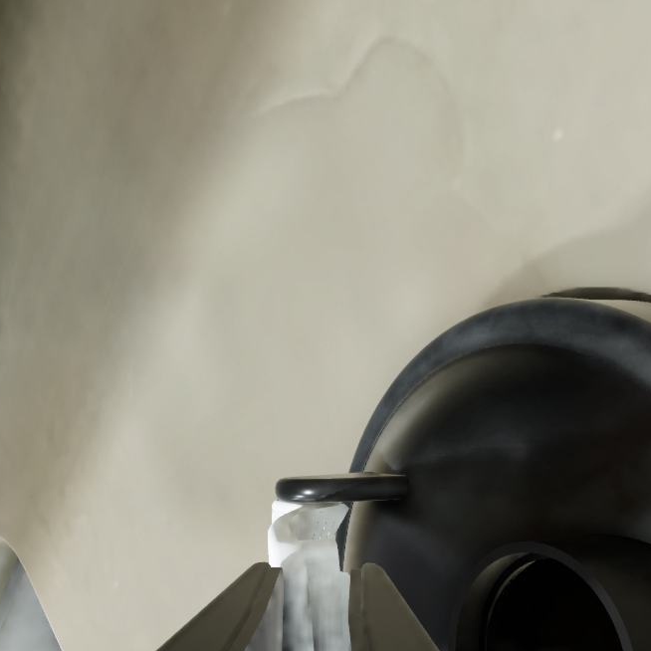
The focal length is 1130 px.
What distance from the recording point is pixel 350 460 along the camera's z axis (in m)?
0.231

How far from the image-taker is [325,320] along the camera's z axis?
236mm

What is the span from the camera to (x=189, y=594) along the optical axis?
0.909ft

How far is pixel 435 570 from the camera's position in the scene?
0.155m

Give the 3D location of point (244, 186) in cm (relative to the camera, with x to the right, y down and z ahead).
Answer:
(-1.8, -3.2, 25.6)

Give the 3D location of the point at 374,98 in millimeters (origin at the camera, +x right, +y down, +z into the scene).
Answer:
(10, -45, 222)

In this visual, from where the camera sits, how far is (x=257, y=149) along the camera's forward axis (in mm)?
252

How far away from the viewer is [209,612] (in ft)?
0.285

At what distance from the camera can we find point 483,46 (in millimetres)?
200

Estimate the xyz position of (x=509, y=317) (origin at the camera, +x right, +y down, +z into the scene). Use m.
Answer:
(0.028, -0.001, 0.172)

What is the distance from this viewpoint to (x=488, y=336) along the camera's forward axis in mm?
175

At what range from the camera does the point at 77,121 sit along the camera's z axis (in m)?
0.313
